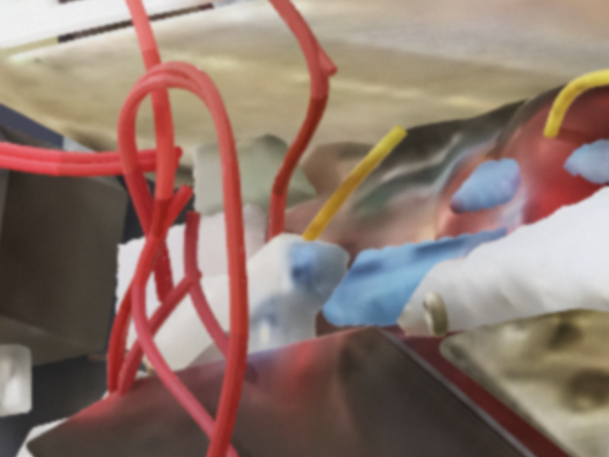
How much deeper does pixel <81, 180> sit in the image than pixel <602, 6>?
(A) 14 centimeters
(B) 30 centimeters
A

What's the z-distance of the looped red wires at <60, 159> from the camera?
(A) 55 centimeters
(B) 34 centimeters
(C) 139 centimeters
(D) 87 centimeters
D

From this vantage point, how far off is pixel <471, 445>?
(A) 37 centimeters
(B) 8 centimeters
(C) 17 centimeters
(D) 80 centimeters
D

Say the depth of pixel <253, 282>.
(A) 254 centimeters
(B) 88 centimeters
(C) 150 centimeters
B

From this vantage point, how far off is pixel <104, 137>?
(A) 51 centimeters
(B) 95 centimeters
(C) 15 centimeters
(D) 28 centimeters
B

